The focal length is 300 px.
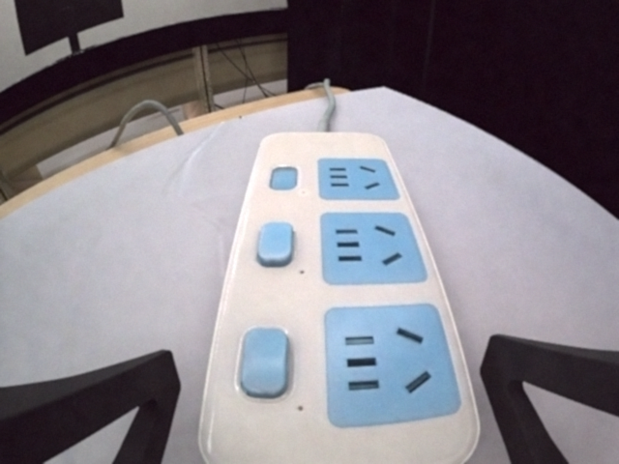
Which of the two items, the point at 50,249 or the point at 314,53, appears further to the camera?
the point at 314,53

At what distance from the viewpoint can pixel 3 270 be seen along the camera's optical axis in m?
0.12

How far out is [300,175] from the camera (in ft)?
0.43

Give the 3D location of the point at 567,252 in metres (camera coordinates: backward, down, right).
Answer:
(-0.136, 0.013, 0.161)

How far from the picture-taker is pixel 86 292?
0.391 ft

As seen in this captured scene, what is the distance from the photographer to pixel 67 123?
1.03m

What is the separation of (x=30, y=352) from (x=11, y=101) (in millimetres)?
1406

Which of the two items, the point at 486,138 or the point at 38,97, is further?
the point at 38,97

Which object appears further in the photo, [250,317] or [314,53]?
[314,53]

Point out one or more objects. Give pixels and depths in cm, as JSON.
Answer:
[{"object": "grey cable", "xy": [119, 131], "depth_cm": 27.8}, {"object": "white power strip", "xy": [357, 283], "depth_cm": 8.9}]

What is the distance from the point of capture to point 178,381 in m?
0.07

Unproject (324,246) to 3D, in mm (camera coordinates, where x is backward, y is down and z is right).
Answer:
(-101, 5, 5)

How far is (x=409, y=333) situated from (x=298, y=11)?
1.52 metres

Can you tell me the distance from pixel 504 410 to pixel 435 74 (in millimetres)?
1212

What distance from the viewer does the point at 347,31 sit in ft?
3.25

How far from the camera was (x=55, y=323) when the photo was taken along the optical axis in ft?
0.34

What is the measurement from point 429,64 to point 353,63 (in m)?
0.31

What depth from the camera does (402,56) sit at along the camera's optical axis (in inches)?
41.35
